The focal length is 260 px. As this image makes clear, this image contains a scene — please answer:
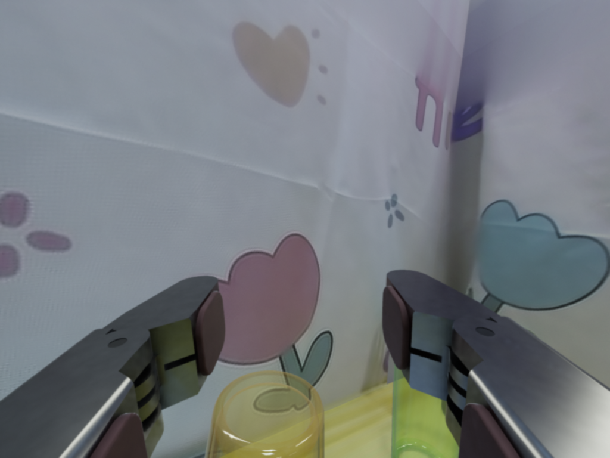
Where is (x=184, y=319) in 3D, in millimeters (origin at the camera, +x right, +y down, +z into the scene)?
(-45, 33, 96)

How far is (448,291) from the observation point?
0.369ft

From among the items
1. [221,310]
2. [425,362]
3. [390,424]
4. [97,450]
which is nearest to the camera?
[97,450]

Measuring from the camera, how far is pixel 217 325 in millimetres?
120

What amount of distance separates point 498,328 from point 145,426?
0.12 meters

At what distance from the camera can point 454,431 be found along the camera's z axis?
8.3 cm

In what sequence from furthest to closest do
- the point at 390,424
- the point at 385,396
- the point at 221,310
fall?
the point at 385,396 > the point at 390,424 > the point at 221,310

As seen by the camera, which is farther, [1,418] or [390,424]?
[390,424]

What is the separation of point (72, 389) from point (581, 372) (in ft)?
0.41

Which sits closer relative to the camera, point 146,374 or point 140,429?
point 140,429

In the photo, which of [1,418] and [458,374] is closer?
[1,418]

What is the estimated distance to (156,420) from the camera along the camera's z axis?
8.5 cm

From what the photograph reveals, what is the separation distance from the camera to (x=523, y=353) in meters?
0.07

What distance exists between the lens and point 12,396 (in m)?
0.06

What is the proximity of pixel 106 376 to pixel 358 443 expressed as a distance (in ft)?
1.07

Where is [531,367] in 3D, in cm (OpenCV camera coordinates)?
(5.7, 3.5, 6.5)

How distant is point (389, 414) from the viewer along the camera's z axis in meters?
0.34

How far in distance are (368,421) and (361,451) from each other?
0.157ft

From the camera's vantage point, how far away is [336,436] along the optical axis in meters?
0.30

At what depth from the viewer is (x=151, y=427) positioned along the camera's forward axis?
8.3cm

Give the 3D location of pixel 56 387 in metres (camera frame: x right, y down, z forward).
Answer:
(-0.061, 0.039, 0.063)

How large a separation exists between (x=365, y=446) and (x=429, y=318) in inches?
11.45

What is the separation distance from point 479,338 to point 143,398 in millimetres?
106
